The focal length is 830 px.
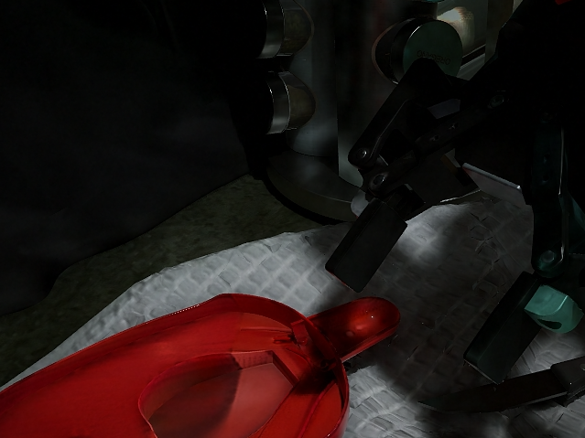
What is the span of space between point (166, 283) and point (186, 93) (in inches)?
6.98

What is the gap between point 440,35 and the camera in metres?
0.495

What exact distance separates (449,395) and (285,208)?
224 millimetres

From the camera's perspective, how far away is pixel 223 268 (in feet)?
1.625

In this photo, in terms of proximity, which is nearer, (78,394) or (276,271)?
(78,394)

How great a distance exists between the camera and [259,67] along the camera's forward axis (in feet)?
2.318

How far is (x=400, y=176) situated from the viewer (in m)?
0.343

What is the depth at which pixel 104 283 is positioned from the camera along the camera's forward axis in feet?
1.757

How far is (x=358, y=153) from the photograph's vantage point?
0.364m

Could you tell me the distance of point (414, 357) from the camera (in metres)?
0.453

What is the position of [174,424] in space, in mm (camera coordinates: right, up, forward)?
(-60, -104, 417)

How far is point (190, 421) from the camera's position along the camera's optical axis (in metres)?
0.418

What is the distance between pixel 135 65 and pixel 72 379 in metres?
0.273

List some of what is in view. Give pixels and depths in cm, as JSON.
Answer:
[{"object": "knife", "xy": [554, 379], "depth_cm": 42.6}]

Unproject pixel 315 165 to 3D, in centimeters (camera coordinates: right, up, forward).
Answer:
(1.7, 3.9, 60.3)

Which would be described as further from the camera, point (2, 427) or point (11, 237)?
point (11, 237)

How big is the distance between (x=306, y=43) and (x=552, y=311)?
0.336 m

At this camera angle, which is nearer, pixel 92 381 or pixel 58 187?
pixel 92 381
